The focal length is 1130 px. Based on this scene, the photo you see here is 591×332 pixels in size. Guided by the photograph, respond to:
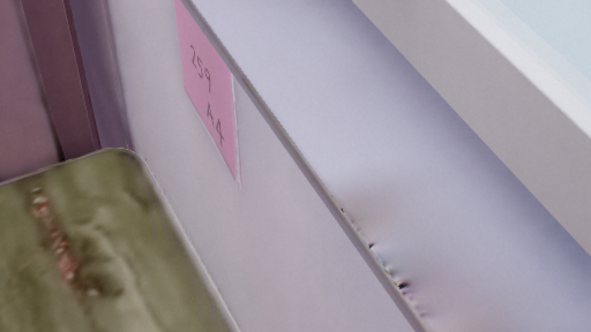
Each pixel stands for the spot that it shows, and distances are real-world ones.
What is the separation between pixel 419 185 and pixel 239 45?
20.1cm

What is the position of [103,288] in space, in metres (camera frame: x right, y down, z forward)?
(-0.222, 0.142, 1.302)

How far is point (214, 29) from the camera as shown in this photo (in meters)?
0.852

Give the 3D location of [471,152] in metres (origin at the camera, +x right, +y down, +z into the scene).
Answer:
(0.114, -0.009, 0.727)

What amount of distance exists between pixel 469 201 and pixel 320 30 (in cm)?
21.3

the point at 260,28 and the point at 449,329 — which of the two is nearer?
the point at 449,329

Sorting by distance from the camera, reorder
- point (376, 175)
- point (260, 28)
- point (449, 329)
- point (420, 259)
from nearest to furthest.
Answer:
point (449, 329) < point (420, 259) < point (376, 175) < point (260, 28)

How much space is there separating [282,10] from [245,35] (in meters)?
0.041

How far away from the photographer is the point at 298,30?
2.767 feet

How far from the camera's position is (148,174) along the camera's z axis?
1.450 metres

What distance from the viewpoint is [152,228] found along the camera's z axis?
4.506 feet

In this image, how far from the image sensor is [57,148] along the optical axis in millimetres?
1451

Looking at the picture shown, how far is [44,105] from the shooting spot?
139.1 cm

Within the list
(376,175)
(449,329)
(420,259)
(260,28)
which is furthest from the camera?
(260,28)

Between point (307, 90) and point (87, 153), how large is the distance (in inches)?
29.85

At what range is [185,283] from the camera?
130.2 cm

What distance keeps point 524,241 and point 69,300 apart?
749 millimetres

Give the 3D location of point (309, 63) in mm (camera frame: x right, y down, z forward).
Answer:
(10, -74, 811)

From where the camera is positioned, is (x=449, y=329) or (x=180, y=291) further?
(x=180, y=291)

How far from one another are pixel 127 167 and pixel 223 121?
1.594 ft

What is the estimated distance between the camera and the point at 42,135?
4.682ft

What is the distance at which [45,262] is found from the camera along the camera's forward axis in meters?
1.340

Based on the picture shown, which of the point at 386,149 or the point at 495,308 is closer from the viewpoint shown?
the point at 495,308
